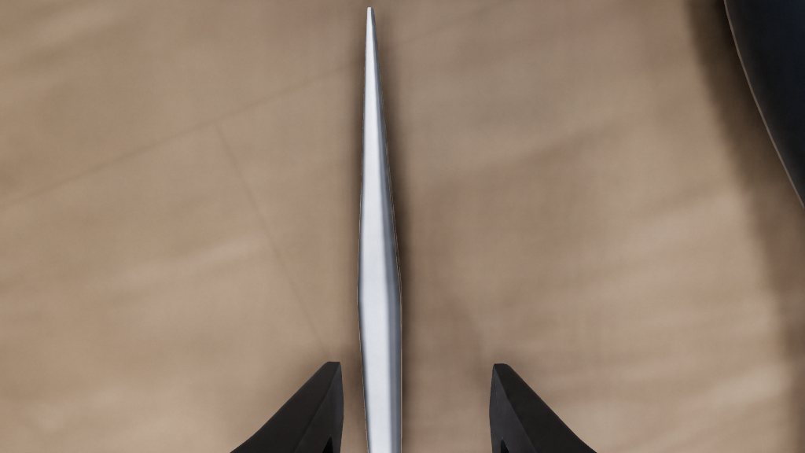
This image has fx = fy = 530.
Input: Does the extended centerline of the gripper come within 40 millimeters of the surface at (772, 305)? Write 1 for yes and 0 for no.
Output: 0
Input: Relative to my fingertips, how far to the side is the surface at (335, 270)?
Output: From here, 18 millimeters to the left.
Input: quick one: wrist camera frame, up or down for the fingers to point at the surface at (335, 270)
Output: Go up to aim at the surface at (335, 270).
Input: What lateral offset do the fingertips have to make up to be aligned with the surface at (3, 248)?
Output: Something like 90 millimeters to the left.
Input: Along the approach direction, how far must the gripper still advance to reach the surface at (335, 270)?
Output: 12 millimeters from the fingertips.
